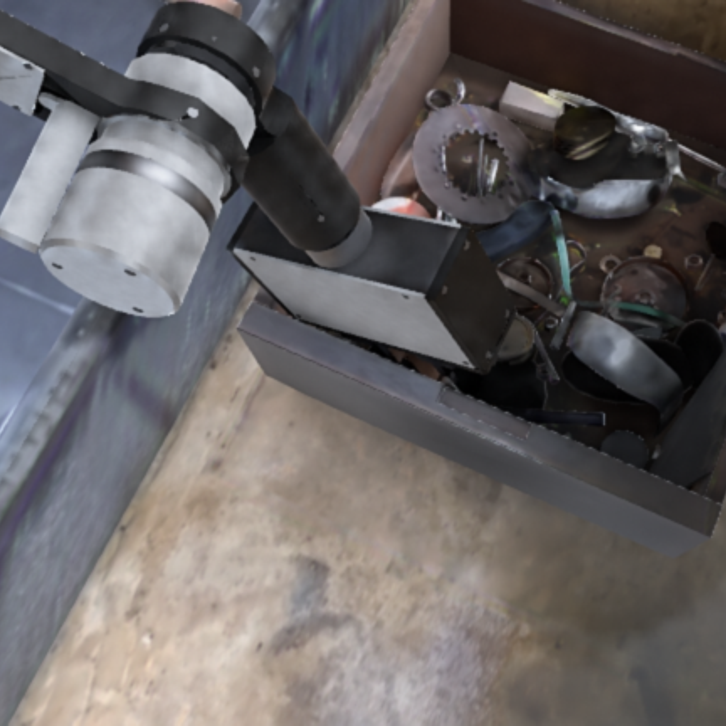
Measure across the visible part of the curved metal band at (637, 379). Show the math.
Actual span ~ 9.2 cm
Edges: (574, 320), (675, 415)
Span in the image = sqrt((675 - 574)**2 + (415 - 320)**2) = 139 px
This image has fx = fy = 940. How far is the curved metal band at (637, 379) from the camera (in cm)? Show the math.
Depth = focal length * actual span / span in the image = 940 * 9.2 / 139 = 62.2 cm
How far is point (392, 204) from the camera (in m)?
0.688
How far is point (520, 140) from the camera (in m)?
0.702
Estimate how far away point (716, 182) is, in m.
0.689
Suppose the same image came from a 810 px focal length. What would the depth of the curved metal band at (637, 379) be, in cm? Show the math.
Depth = focal length * actual span / span in the image = 810 * 9.2 / 139 = 53.6 cm
